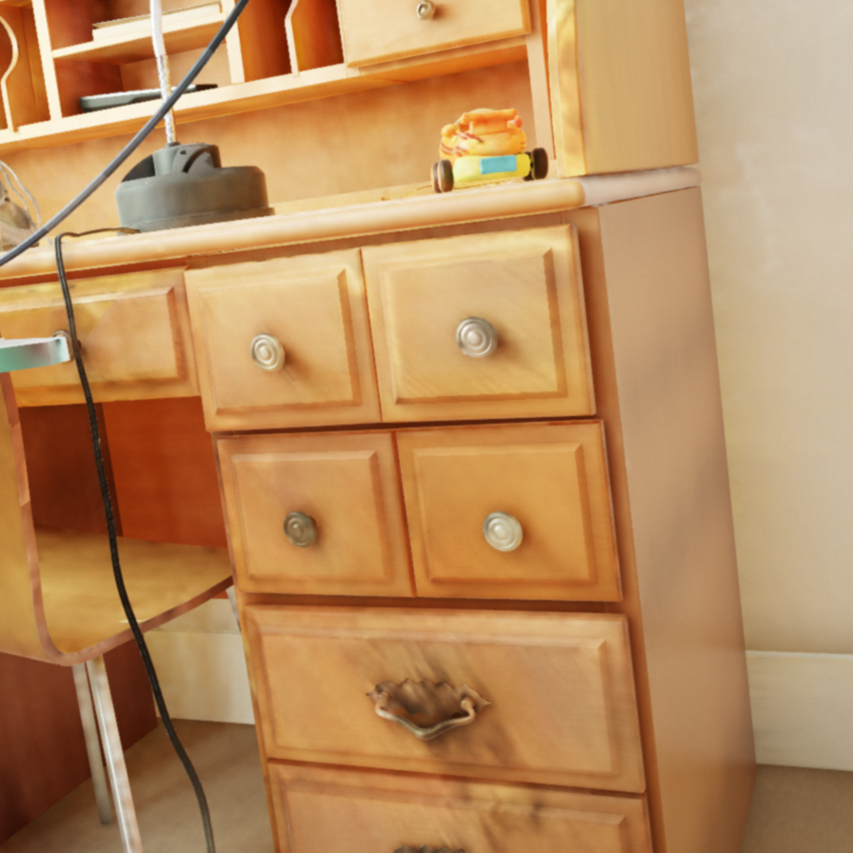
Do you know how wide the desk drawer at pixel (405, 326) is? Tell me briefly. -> 0.143 meters wide.
